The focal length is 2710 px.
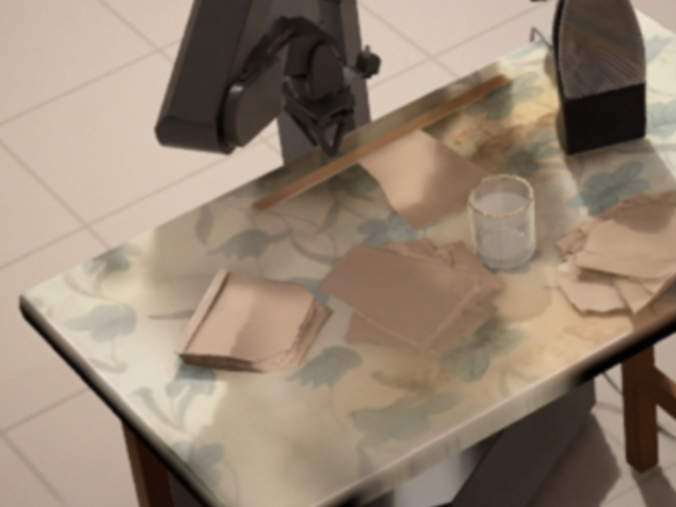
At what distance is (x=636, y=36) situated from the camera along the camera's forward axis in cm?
373.4

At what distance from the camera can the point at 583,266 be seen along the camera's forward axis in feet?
11.795

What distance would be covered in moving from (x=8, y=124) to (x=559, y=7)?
6.327ft

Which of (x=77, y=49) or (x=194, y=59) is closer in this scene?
(x=194, y=59)

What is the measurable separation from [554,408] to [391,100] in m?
1.112

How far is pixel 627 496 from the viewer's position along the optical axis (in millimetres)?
4410

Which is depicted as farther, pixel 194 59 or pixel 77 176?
pixel 77 176

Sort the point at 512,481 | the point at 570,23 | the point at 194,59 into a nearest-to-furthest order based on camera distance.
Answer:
the point at 194,59 → the point at 570,23 → the point at 512,481

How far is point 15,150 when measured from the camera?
5.312 meters

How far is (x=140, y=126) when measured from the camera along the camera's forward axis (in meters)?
5.330

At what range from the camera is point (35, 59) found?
5.547 metres

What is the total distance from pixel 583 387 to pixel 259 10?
1262 millimetres

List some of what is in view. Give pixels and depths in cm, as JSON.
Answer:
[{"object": "black iron", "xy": [605, 118], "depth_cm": 378.1}, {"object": "long brown strip", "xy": [409, 127], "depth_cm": 389.3}]

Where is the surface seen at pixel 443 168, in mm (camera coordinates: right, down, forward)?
(149, -119, 3817)

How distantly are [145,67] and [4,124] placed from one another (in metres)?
0.316

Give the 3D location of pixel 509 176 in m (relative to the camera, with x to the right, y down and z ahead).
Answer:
(0.229, -0.103, 3.640)

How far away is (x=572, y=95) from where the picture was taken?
3739 mm

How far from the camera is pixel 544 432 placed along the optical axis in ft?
14.309
